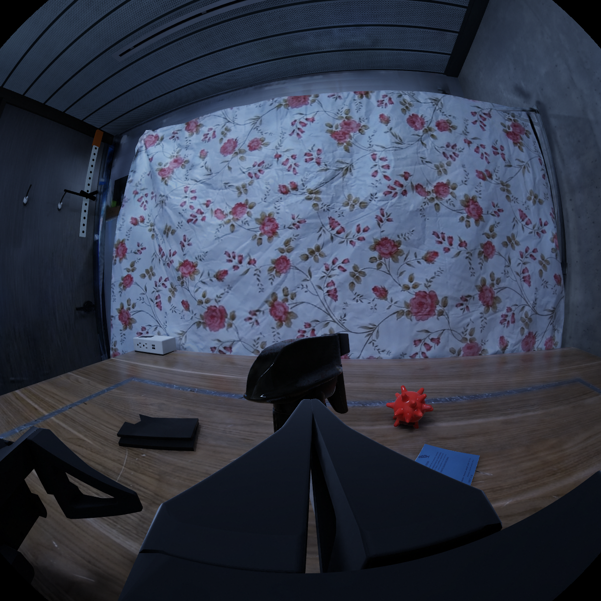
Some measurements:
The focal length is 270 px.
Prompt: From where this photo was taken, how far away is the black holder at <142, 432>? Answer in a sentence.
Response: The distance between the lens and the black holder at <142, 432> is 30.9 cm.

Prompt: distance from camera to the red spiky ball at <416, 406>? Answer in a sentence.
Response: From where the picture was taken, the red spiky ball at <416, 406> is about 33.6 cm away.

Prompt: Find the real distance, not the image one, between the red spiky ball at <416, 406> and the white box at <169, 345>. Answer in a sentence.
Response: The actual distance between the red spiky ball at <416, 406> and the white box at <169, 345> is close to 72.6 cm.

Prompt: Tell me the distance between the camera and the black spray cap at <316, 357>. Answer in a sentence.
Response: The black spray cap at <316, 357> appears at a camera distance of 15.2 cm.

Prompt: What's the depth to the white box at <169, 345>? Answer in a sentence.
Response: The white box at <169, 345> is at a depth of 77.7 cm.

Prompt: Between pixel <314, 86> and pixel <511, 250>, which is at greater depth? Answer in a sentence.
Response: Of pixel <314, 86> and pixel <511, 250>, the more distant from the viewpoint is pixel <314, 86>.

